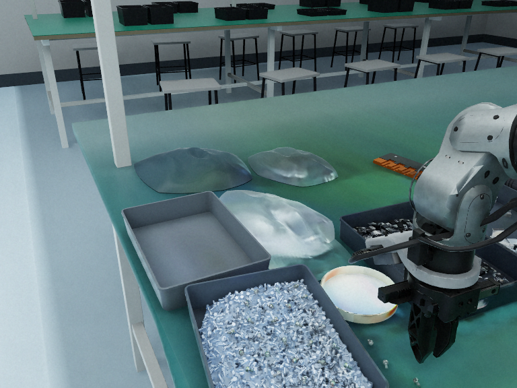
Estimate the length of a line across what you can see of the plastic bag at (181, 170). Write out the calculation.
Physical size ≈ 22.8 cm
Edges: (135, 170), (249, 170)
Apparent size = 249 - 135 = 114 px
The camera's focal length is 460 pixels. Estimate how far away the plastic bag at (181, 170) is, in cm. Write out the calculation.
Depth = focal length × physical size / apparent size = 460 × 22.8 / 114 = 92.0 cm
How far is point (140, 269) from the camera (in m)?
0.635
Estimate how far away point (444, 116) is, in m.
1.265
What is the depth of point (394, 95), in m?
1.458
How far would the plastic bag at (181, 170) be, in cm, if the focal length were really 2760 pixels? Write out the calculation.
Depth = focal length × physical size / apparent size = 2760 × 22.8 / 114 = 552.0 cm
